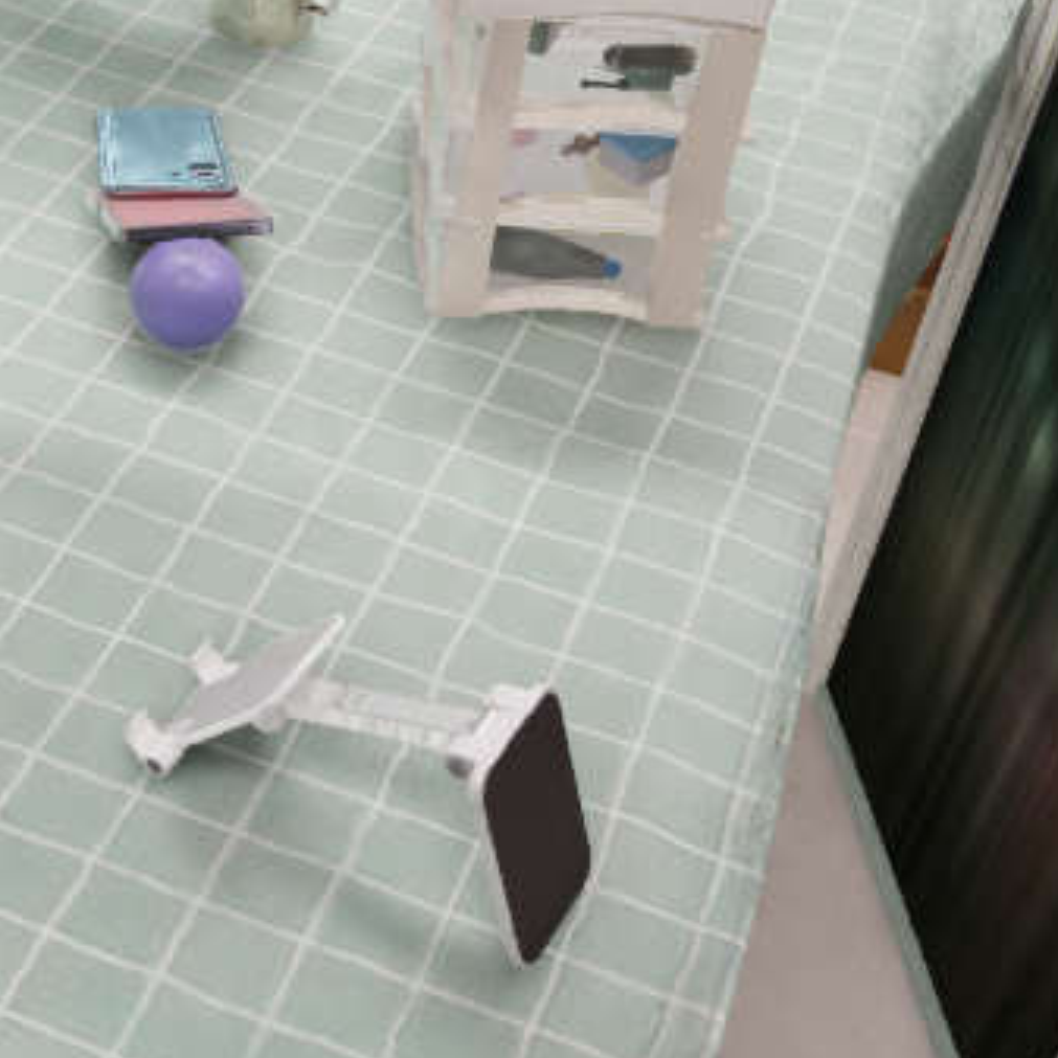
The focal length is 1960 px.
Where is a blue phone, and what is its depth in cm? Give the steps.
Pixel: (177, 142)
Edges: (97, 153), (228, 153)
Size in pixels = 228 − 97 = 131 px
Real size ≈ 7.5 cm
Depth = focal length × real size ÷ size in pixels = 1960 × 7.5 ÷ 131 = 112.2 cm
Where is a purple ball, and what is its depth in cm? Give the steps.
Pixel: (183, 299)
Edges: (128, 295), (244, 295)
Size in pixels = 244 − 128 = 116 px
Real size ≈ 6.1 cm
Depth = focal length × real size ÷ size in pixels = 1960 × 6.1 ÷ 116 = 103.1 cm
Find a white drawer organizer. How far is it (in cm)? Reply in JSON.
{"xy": [657, 14], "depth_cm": 97.5}
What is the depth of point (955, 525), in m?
1.595
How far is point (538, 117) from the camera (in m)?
1.011
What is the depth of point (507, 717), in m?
0.761
